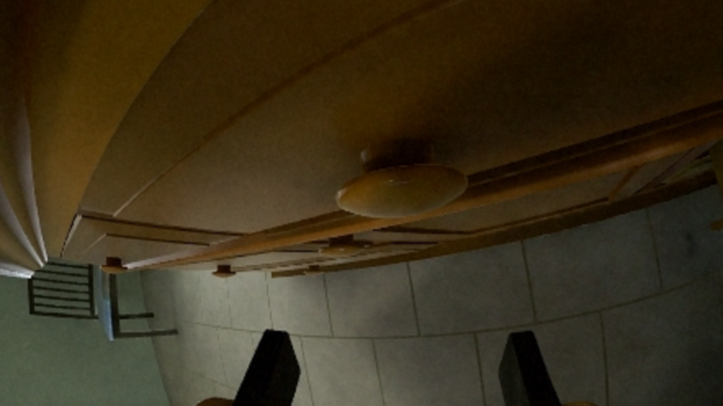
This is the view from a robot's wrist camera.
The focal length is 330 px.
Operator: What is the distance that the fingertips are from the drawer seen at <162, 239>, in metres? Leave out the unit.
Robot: 0.24
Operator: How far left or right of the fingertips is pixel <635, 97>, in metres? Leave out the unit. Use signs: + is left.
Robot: -0.08
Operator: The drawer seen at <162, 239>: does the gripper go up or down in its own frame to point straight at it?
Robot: down
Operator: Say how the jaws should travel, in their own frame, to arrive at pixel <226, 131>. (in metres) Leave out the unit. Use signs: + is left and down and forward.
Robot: 0.05, -0.07, 0.01
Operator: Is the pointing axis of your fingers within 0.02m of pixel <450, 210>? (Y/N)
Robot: N
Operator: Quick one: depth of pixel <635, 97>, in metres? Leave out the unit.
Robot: 0.09
